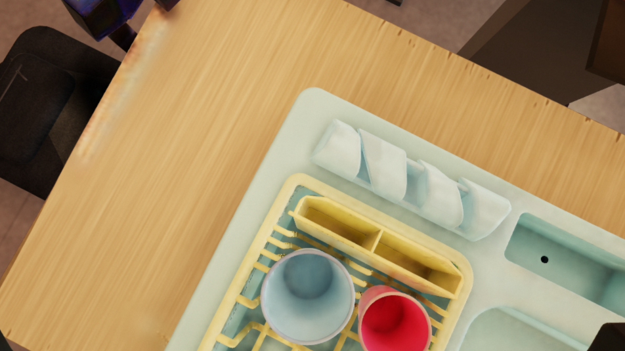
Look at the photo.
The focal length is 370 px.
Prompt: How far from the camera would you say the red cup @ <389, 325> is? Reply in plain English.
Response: About 26.1 centimetres.

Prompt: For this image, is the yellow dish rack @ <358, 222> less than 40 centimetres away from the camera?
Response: Yes

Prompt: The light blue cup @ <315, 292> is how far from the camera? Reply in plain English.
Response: Around 26.2 centimetres.

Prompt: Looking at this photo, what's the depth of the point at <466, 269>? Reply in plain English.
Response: Roughly 22.8 centimetres from the viewpoint.

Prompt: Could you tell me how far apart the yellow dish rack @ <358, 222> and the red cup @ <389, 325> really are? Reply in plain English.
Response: Somewhere around 8.0 centimetres.

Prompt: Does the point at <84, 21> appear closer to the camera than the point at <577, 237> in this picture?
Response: No

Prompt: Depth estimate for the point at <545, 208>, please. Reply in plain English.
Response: Estimated at 23.7 centimetres.

